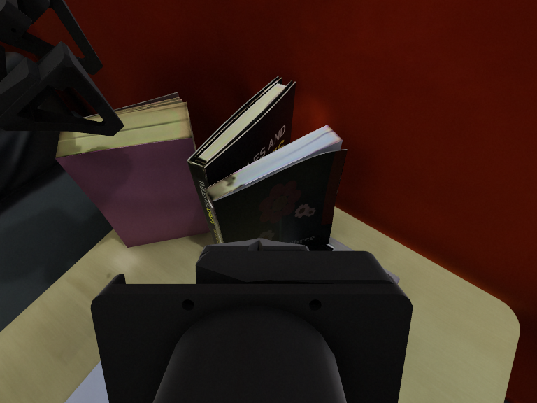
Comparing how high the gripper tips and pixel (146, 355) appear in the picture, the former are higher.
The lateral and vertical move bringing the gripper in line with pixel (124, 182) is 154 millimetres to the left and 10 millimetres up.
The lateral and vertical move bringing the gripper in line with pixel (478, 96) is 186 millimetres to the right and 98 millimetres up.
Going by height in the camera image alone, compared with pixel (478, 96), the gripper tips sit lower.
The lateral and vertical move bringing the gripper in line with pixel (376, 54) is 108 millimetres to the right and 138 millimetres up.
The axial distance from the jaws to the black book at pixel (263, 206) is 112 millimetres.
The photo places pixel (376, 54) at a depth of 287 millimetres.
